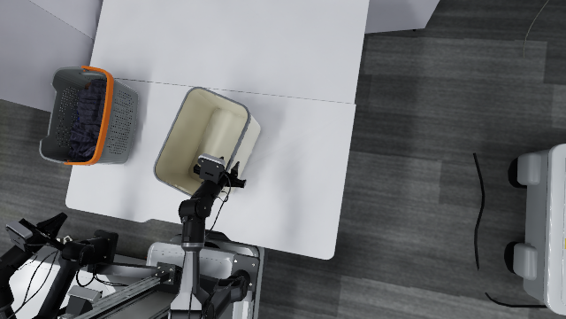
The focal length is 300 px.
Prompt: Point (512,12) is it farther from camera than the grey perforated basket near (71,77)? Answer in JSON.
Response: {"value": true}

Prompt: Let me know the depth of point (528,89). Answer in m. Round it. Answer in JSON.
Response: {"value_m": 1.7}

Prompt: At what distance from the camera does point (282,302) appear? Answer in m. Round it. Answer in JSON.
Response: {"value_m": 1.8}

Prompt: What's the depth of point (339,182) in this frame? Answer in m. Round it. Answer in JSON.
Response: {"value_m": 1.1}

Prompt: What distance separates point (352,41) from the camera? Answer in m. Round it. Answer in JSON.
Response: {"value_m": 1.2}

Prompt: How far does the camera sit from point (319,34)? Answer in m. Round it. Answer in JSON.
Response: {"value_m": 1.2}

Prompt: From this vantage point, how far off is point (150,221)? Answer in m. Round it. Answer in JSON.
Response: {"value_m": 2.1}

